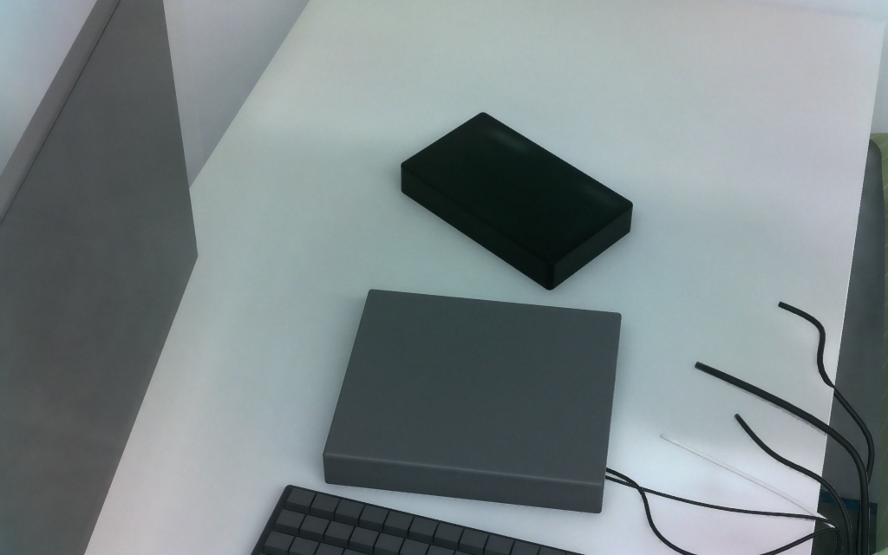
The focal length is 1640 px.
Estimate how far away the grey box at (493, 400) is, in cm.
126.6
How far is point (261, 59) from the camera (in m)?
1.965
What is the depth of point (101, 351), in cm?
102.2
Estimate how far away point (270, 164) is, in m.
1.548
